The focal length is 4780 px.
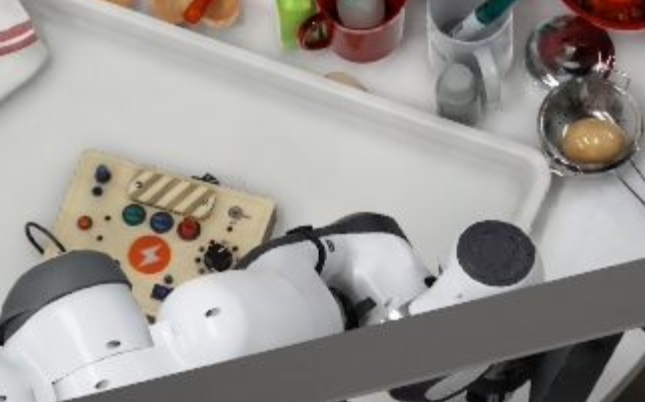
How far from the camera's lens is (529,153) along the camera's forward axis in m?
4.59

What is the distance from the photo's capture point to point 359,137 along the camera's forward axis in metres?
4.64

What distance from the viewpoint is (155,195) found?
458.1 centimetres

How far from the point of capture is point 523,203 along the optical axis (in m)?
4.59

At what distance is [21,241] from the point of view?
460.4 centimetres

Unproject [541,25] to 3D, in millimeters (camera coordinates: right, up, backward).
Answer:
(215, 173, -4689)

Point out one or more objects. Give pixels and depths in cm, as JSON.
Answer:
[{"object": "steel colander", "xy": [589, 101], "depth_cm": 464.0}]

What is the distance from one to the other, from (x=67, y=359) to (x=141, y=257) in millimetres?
677

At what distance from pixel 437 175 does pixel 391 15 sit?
0.18 m

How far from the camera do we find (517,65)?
4.67 m

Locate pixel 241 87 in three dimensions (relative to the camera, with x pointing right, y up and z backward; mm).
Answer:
(-79, 111, -4669)

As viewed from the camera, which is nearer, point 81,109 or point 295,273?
point 295,273

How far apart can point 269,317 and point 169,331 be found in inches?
3.30

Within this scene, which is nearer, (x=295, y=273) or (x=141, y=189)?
(x=295, y=273)

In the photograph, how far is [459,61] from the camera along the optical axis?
4.61 m

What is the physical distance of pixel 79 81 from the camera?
4679 mm

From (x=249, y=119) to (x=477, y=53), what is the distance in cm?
23.8
